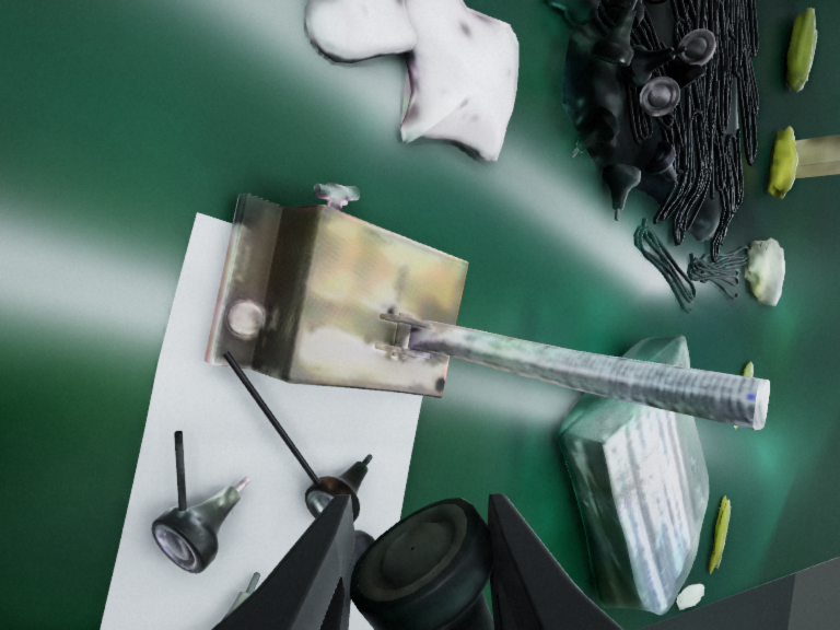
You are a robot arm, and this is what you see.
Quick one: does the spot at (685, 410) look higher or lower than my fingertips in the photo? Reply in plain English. In the photo, the spot at (685, 410) appears higher than the fingertips.
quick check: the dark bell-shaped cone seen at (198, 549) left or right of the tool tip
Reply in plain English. Pretty sure it's left.
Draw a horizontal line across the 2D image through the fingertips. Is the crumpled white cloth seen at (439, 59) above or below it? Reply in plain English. In the 2D image, the crumpled white cloth seen at (439, 59) is above the fingertips.
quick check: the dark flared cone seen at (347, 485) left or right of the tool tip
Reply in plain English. Pretty sure it's left.
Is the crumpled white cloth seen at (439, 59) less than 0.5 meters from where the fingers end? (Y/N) Y.
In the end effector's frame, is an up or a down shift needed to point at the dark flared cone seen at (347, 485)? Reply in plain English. Move the gripper down.
